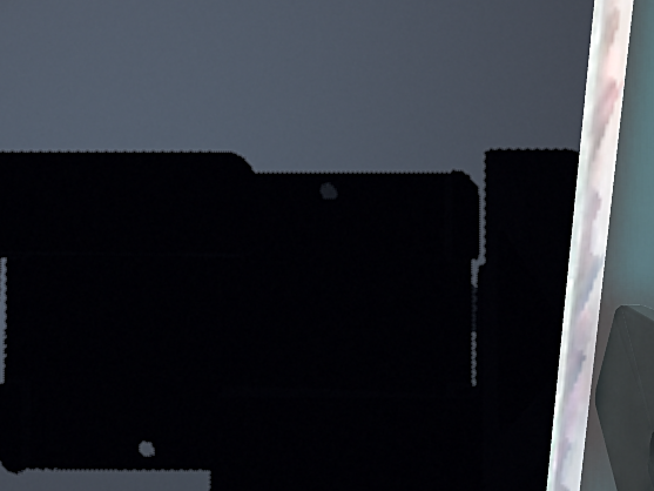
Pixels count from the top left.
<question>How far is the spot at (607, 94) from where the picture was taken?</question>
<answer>4in</answer>
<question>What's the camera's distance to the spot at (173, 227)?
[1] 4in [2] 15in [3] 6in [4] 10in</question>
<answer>1</answer>
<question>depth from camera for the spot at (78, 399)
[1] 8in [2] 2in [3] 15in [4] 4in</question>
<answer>4</answer>
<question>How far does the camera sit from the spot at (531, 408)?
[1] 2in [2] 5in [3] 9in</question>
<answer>2</answer>
